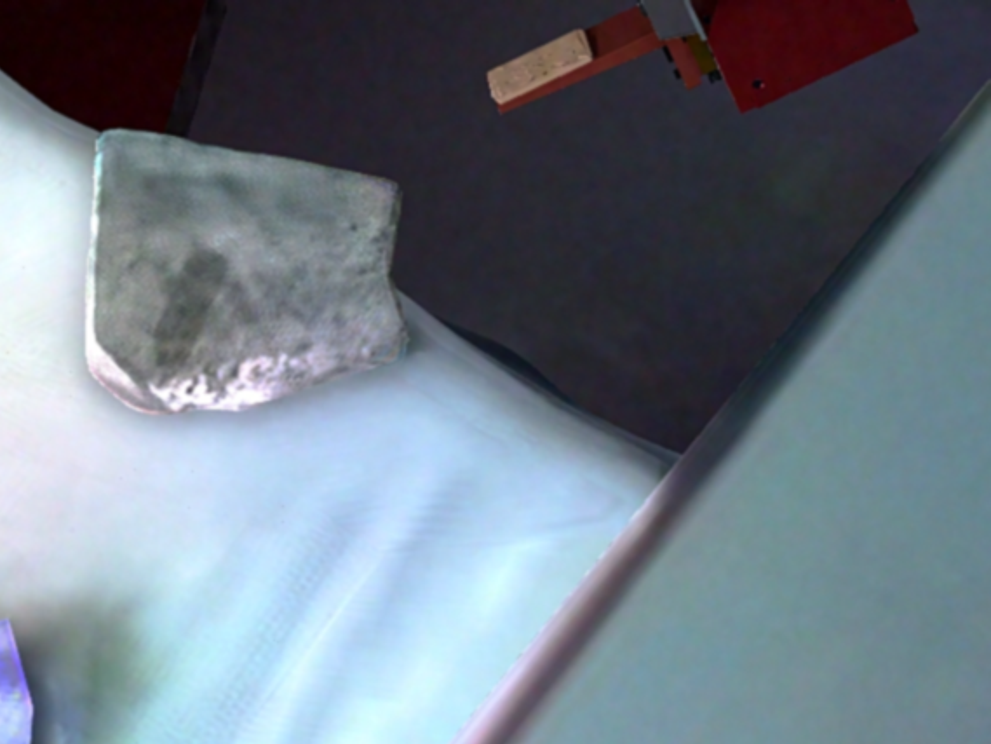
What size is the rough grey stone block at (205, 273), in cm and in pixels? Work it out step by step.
Physical size ≈ 11.8 cm
Endpoints: (87, 270), (393, 278)
Apparent size = √((393 - 87)² + (278 - 270)²) = 306 px
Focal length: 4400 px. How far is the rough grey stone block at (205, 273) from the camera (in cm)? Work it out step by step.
Depth = focal length · physical size / apparent size = 4400 · 11.8 / 306 = 169.7 cm
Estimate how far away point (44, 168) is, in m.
1.745
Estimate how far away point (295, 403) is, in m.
1.698
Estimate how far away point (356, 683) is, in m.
1.645
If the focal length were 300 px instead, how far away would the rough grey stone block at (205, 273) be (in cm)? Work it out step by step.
Depth = focal length · physical size / apparent size = 300 · 11.8 / 306 = 11.6 cm
